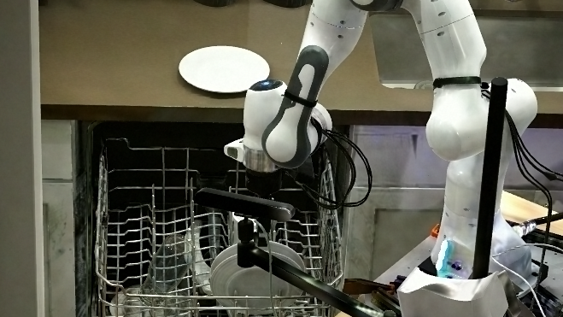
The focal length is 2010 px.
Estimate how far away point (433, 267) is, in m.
3.974
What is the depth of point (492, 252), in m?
3.896
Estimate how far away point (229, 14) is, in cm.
472.7
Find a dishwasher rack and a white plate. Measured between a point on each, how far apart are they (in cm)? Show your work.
Dishwasher rack: pixel (198, 269), depth ~ 446.1 cm
White plate: pixel (247, 69), depth ~ 450.4 cm
Gap in the image plane ~ 45.9 cm
Depth gap = 450.4 - 446.1 = 4.3 cm
Distance = sqrt(gap in the image plane**2 + depth gap**2) = sqrt(45.9**2 + 4.3**2) = 46.1 cm
